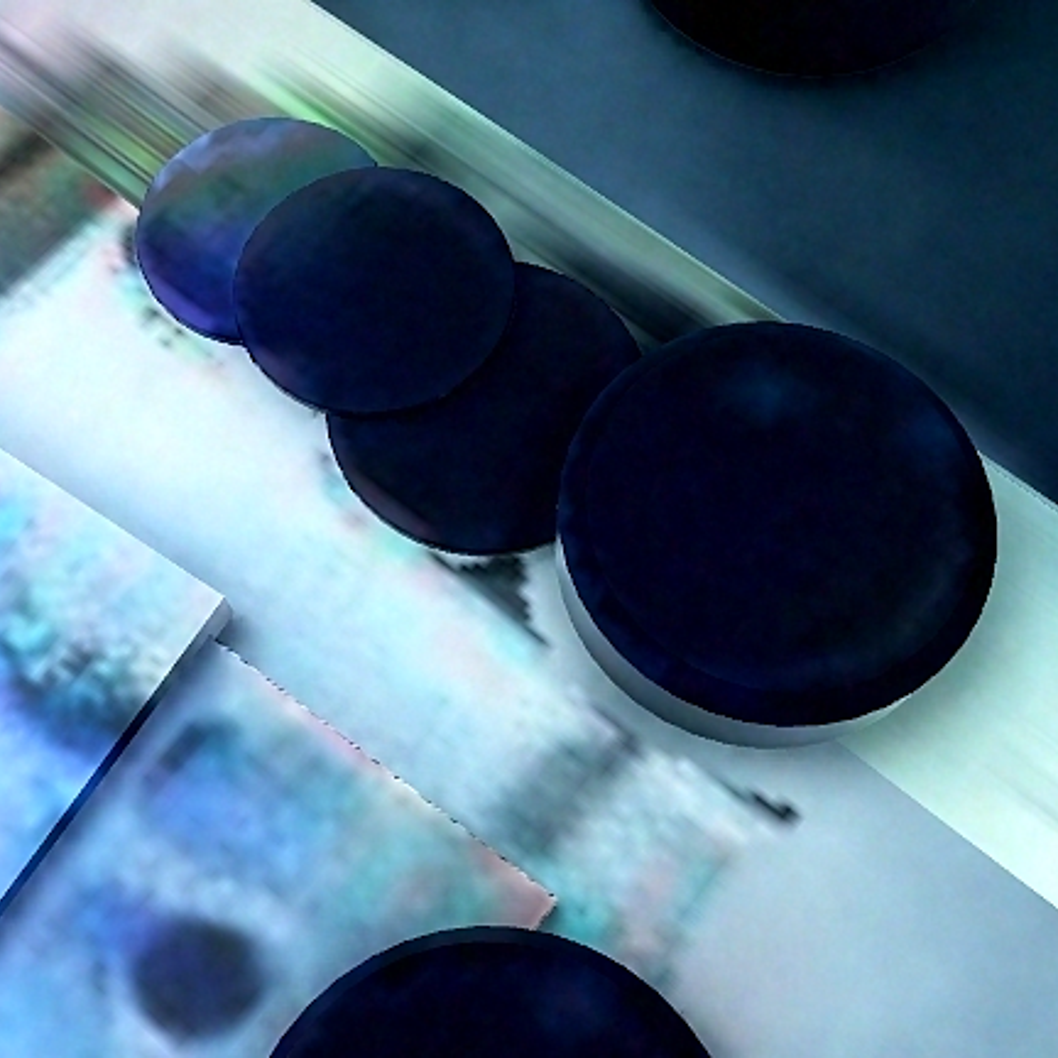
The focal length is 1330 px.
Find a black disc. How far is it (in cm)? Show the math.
Position in the image: (429, 287)
Endpoints: (232, 293), (516, 293)
Size in pixels = 516 − 232 = 284 px
Physical size ≈ 4.4 cm
Depth = focal length × physical size / size in pixels = 1330 × 4.4 / 284 = 20.6 cm
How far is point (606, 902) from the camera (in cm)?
17.6
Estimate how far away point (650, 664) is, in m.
0.171
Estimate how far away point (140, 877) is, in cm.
17.6
